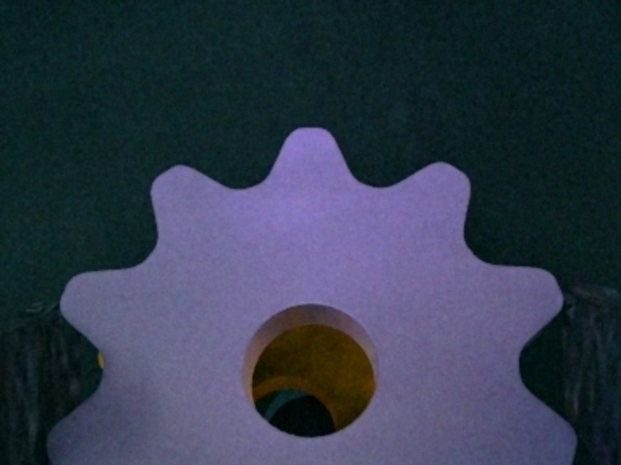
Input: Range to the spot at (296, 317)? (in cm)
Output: Around 9.7 centimeters
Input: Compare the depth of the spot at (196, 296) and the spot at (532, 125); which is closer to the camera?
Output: The spot at (196, 296)
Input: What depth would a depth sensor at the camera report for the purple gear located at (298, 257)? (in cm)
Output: Around 9.5 centimeters
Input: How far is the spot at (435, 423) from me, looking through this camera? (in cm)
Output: Around 8.8 centimeters
